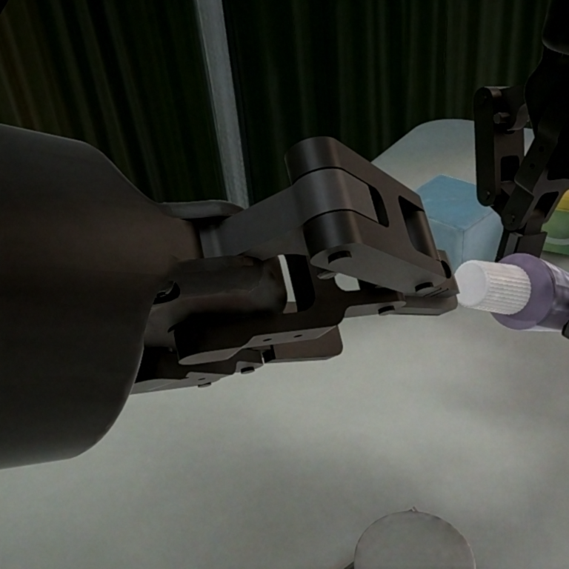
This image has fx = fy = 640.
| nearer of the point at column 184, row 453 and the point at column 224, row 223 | The point at column 224, row 223 |
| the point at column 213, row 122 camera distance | 904 millimetres |
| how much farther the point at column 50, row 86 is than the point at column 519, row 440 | 216 millimetres |
